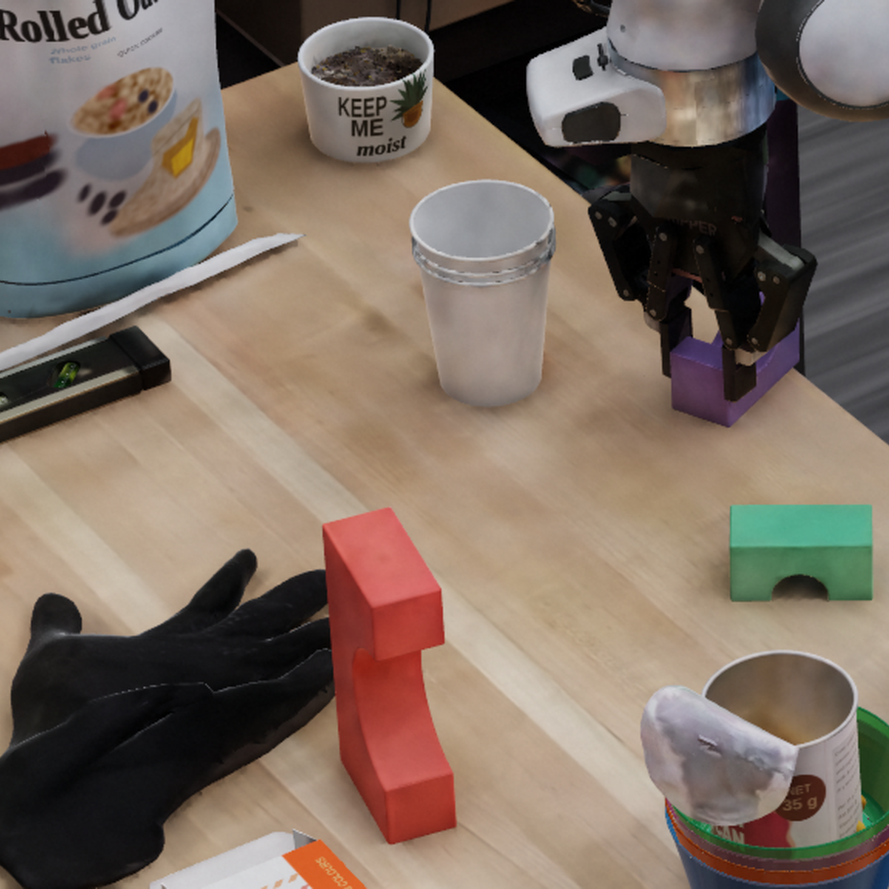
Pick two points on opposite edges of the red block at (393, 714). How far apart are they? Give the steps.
True span ≈ 16.8 cm
Edge pixels: (377, 509), (404, 841)
Span in the image = √((404 - 377)² + (841 - 509)²) = 333 px
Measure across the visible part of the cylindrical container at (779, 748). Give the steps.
True span ≈ 10.2 cm
Edge pixels: (643, 754), (857, 746)
Span in the image = √((857 - 643)² + (754 - 746)²) = 214 px
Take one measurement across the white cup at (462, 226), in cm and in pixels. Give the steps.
True span ≈ 7.9 cm
Edge pixels: (409, 226), (552, 226)
Span in the image = 552 - 409 = 143 px
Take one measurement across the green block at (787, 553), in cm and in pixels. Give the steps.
True span ≈ 7.4 cm
Edge pixels: (730, 553), (873, 553)
Span in the image = 873 - 730 = 143 px
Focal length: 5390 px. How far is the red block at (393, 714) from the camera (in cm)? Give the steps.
Depth = focal length · true span / span in the image = 5390 · 16.8 / 333 = 271.9 cm
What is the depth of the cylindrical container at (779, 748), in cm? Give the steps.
Depth = focal length · true span / span in the image = 5390 · 10.2 / 214 = 256.9 cm
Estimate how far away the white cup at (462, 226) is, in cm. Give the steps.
Depth = focal length · true span / span in the image = 5390 · 7.9 / 143 = 297.8 cm
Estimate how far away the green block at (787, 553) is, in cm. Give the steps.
Depth = focal length · true span / span in the image = 5390 · 7.4 / 143 = 278.9 cm
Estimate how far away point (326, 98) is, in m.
3.168
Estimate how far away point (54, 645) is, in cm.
277.8
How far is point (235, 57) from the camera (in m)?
3.785
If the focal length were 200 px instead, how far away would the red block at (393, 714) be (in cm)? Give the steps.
Depth = focal length · true span / span in the image = 200 · 16.8 / 333 = 10.1 cm
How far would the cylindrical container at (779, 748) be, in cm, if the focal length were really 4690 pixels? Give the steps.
Depth = focal length · true span / span in the image = 4690 · 10.2 / 214 = 223.5 cm
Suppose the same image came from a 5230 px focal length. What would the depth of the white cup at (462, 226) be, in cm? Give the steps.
Depth = focal length · true span / span in the image = 5230 · 7.9 / 143 = 288.9 cm
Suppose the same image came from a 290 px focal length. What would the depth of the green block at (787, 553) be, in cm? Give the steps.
Depth = focal length · true span / span in the image = 290 · 7.4 / 143 = 15.0 cm
